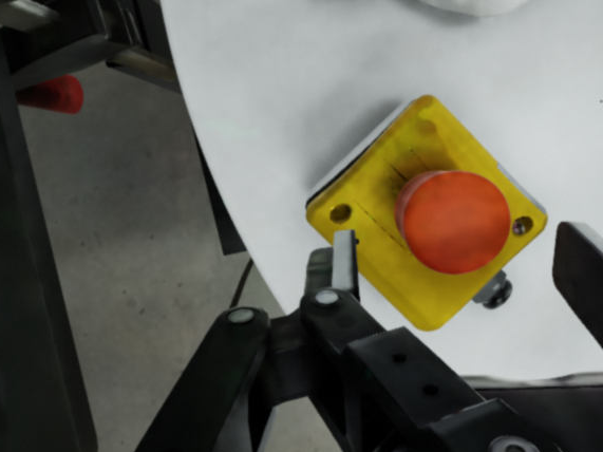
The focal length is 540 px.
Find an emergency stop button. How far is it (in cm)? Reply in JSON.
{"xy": [404, 225], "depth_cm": 18.9}
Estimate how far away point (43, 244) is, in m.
0.226
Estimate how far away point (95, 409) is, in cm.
102.5
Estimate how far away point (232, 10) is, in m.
0.285
